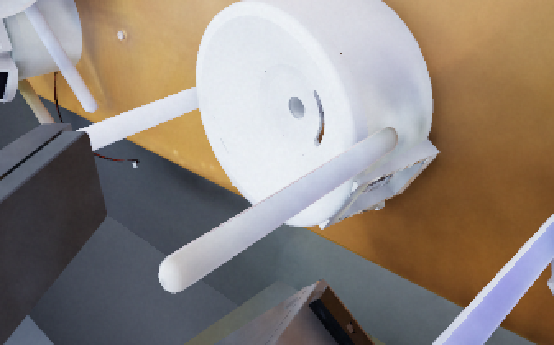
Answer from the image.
the spot at pixel <373, 18> camera range: 20.6 cm
depth to the white plastic housing at <346, 59>: 18.8 cm
the spot at pixel <316, 194> distance from lens: 17.1 cm
